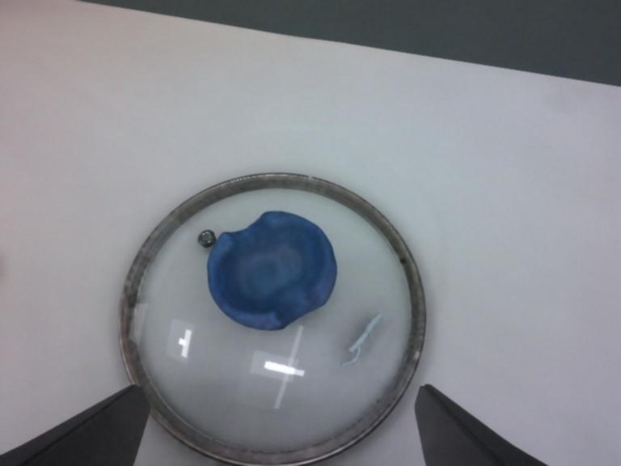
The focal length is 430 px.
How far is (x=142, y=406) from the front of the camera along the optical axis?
0.371 feet

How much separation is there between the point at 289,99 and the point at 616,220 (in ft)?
0.791

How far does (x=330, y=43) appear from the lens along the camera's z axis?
356mm

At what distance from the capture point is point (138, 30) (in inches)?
14.04

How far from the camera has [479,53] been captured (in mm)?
1479

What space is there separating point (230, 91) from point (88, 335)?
198 millimetres

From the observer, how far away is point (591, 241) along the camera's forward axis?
27.4 centimetres

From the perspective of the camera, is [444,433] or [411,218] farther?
[411,218]

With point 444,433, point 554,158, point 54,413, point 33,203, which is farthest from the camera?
point 554,158

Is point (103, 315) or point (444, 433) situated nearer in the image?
point (444, 433)

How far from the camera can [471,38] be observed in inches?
59.70

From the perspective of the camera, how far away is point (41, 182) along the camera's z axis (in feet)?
0.925

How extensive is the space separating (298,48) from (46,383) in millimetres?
294

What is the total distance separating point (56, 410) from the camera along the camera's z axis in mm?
217

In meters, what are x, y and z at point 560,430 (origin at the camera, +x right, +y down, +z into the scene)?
(0.129, 0.102, 0.220)

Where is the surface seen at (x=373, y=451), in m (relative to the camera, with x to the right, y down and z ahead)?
(0.032, 0.109, 0.213)

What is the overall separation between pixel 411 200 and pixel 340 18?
1.472 meters
